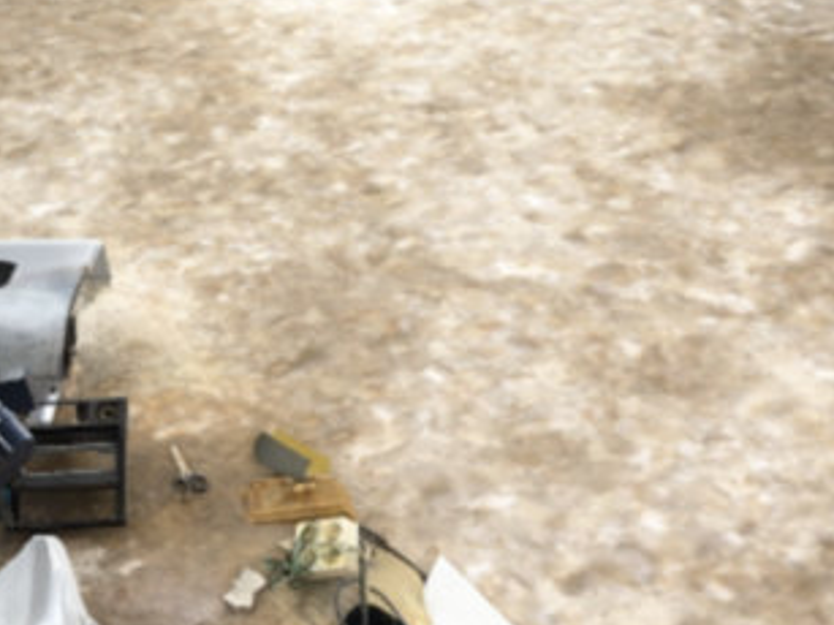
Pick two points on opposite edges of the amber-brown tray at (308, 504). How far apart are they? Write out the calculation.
Real span ≈ 21.5 cm
Edge pixels: (239, 498), (350, 498)
Apparent span = 350 - 239 = 111 px
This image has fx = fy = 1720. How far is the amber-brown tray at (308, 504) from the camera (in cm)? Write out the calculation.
Distance from the camera = focal length * real span / apparent span = 1720 * 21.5 / 111 = 333.2 cm
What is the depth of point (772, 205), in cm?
393.2
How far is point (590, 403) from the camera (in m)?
3.423
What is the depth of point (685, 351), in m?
3.527
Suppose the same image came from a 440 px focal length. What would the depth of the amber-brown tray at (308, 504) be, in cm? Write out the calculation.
Distance from the camera = focal length * real span / apparent span = 440 * 21.5 / 111 = 85.2 cm
